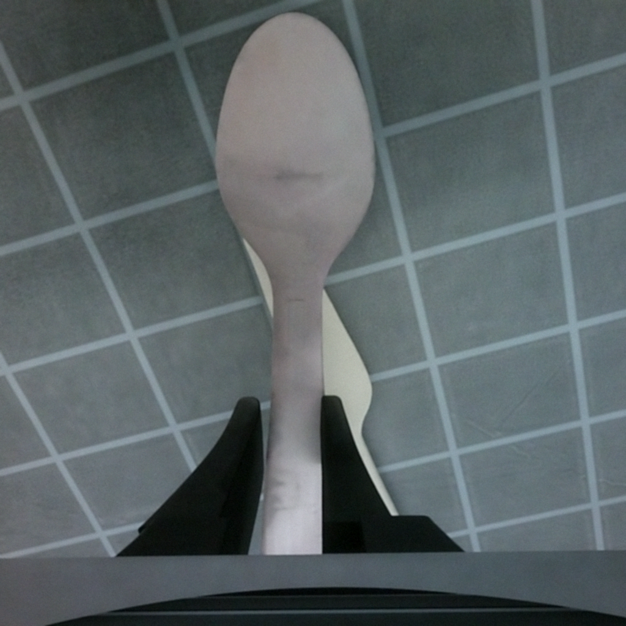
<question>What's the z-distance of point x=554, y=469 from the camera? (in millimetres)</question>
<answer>~192 mm</answer>
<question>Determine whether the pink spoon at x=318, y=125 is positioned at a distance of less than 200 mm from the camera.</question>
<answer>Yes</answer>
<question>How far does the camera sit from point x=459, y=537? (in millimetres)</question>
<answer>~205 mm</answer>
